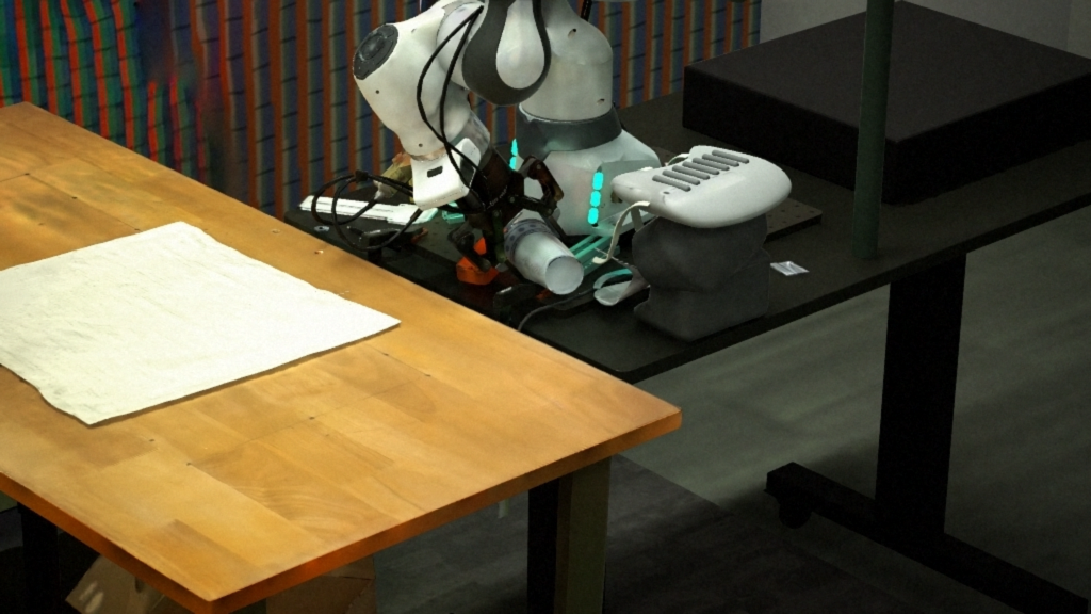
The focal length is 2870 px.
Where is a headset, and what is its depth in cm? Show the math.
Location: (710, 284)
Edge pixels: (669, 334), (706, 146)
Apparent span = √((706 - 669)² + (334 - 146)²) = 192 px
Real span ≈ 22.2 cm
Depth = focal length · real span / apparent span = 2870 · 22.2 / 192 = 331.8 cm
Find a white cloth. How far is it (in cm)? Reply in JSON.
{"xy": [84, 325], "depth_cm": 307.7}
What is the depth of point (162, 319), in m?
3.10
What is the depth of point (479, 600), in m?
4.25
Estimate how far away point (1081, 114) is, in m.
3.88
